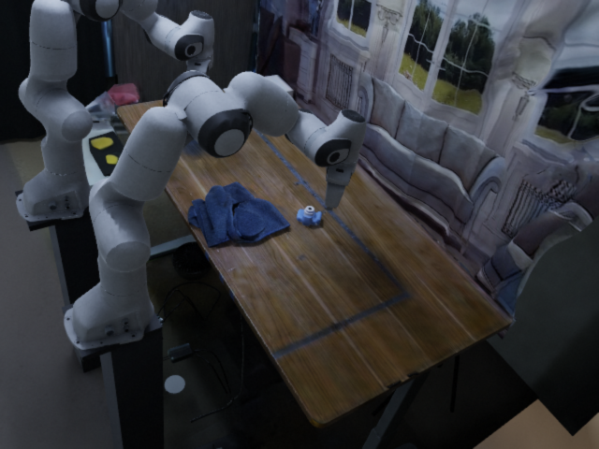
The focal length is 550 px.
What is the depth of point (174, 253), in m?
2.737
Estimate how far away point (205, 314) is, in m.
2.577
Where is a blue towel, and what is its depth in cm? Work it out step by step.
Location: (218, 211)
Endpoints: (211, 187), (255, 243)
Size in pixels = √((255 - 211)² + (243 - 187)²) = 71 px
Actual size ≈ 24.3 cm
Distance from the camera = focal length × actual size / size in pixels = 550 × 24.3 / 71 = 188.2 cm
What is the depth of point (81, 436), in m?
2.083
